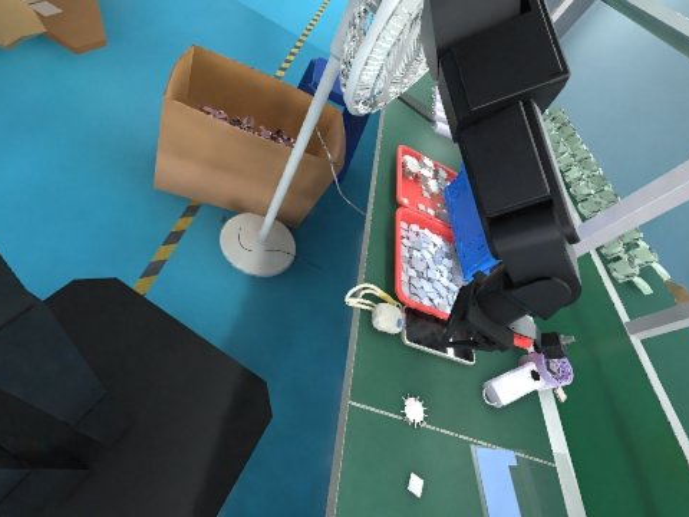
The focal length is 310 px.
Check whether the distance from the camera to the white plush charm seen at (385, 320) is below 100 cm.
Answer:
yes
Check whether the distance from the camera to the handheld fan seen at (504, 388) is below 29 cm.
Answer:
no
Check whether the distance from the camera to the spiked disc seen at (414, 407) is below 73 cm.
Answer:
yes
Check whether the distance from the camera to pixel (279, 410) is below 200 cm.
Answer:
yes
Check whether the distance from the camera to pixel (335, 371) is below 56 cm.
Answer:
no
